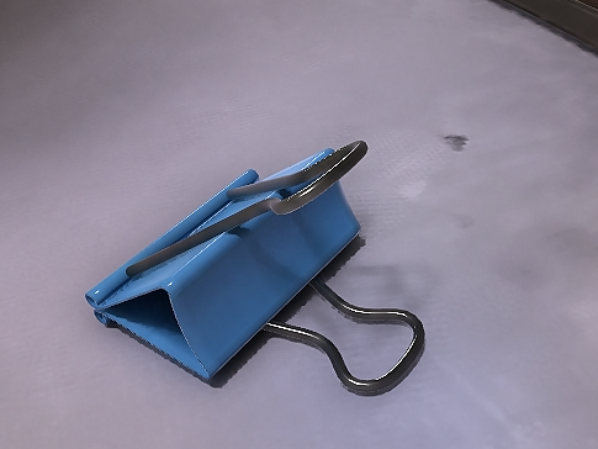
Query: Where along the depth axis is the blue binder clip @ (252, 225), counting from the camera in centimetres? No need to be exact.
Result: about 12 cm
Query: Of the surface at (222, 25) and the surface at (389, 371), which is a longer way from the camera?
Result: the surface at (222, 25)
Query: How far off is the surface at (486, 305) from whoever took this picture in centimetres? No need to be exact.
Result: about 13 cm
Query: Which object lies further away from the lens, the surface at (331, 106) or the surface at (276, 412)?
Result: the surface at (331, 106)
